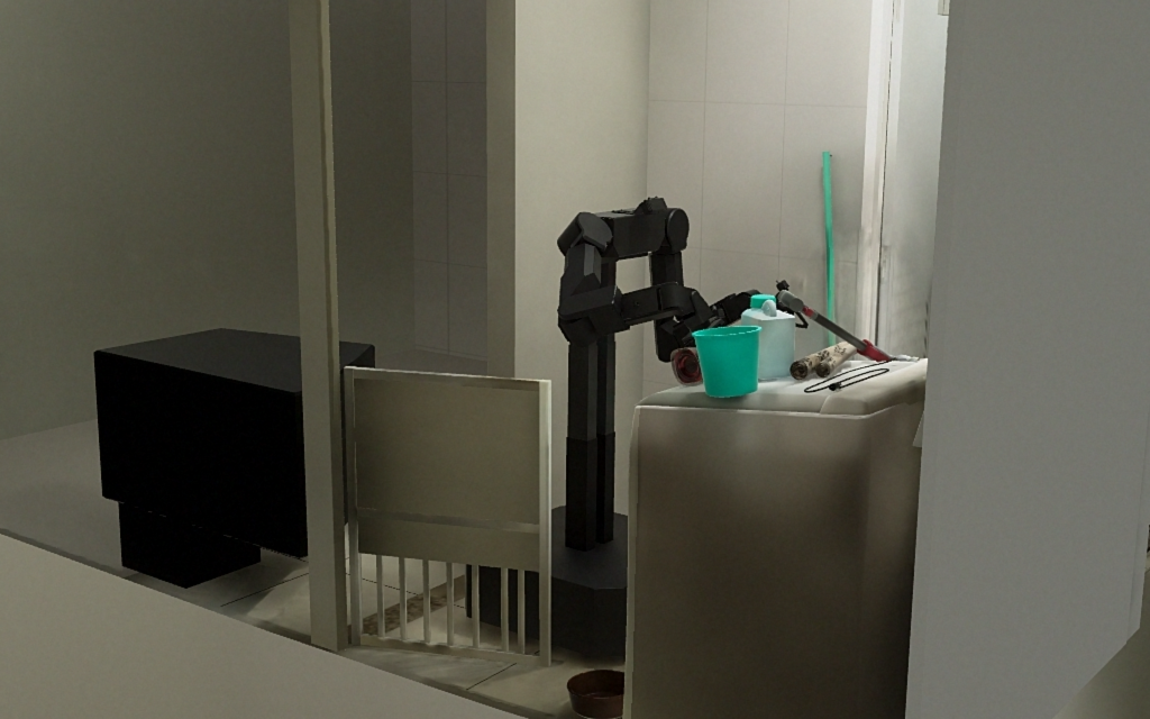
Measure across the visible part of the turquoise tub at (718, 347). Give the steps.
Actual span ≈ 13.9 cm
Edge pixels: (699, 361), (758, 361)
Apparent span = 758 - 699 = 59 px
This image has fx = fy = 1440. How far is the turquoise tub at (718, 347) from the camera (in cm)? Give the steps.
Depth = focal length * actual span / apparent span = 1440 * 13.9 / 59 = 339.3 cm
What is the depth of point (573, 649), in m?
4.180
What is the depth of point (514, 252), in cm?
472.5
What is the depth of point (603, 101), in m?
5.000
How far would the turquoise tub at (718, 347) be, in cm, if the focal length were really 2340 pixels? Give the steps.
Depth = focal length * actual span / apparent span = 2340 * 13.9 / 59 = 551.3 cm
